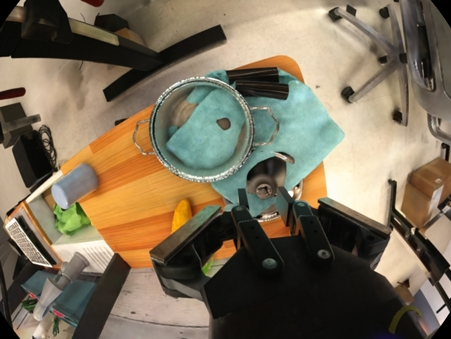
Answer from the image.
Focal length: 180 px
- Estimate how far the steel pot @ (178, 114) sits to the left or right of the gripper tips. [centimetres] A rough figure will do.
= left: 8
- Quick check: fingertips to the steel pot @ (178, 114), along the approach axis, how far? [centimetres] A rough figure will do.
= 4
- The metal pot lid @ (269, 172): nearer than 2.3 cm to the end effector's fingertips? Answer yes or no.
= No.
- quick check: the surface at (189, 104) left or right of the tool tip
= left
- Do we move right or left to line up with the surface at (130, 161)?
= left
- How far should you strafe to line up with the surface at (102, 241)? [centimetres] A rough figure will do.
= left: 28
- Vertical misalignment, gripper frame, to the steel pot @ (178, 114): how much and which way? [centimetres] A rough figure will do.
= up: 8
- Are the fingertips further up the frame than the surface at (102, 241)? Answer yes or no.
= Yes.
